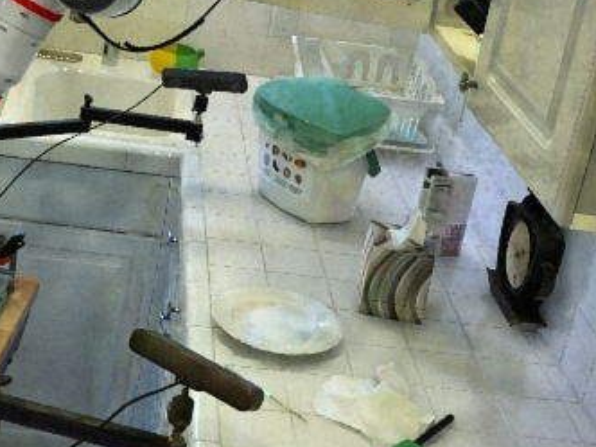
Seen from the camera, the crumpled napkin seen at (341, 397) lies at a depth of 5.8 feet.
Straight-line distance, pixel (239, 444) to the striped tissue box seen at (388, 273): 1.6 feet.
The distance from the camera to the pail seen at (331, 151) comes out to 7.4 feet.
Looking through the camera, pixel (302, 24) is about 10.4 feet away.
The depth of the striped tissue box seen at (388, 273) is 6.6 feet.
